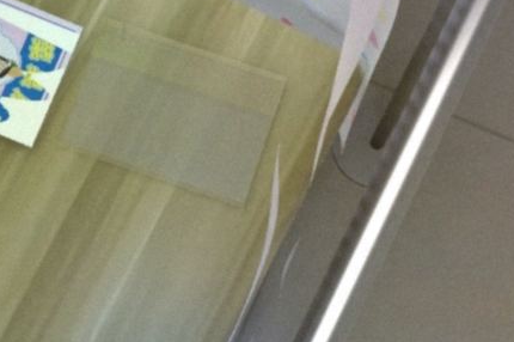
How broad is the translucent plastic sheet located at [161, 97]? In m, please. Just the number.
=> 0.15
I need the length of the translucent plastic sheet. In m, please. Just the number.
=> 0.21
